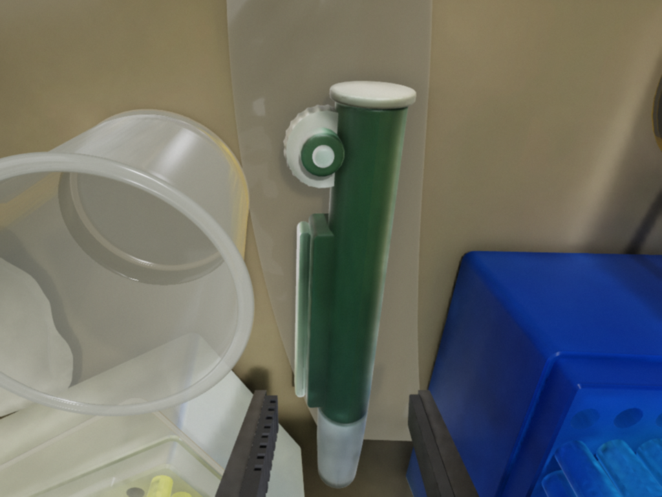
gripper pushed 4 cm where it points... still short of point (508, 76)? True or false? False.
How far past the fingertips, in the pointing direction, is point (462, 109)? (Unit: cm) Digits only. 2.0
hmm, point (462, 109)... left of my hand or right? right
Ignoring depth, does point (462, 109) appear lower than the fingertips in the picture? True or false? False.
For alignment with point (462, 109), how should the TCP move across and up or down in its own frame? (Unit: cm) 3.7 right; 9.2 up
